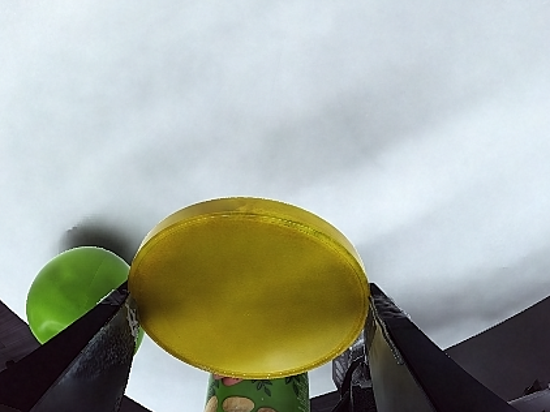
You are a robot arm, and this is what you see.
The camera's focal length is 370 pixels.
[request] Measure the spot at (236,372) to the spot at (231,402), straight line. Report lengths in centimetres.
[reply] 8.4cm.
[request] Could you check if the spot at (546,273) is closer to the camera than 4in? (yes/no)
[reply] No.
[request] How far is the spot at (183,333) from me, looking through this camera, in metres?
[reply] 0.109m.
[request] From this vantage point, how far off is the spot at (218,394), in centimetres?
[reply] 19.6cm.
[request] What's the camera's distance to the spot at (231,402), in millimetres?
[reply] 186mm.
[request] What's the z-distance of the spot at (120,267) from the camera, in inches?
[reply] 8.4in.
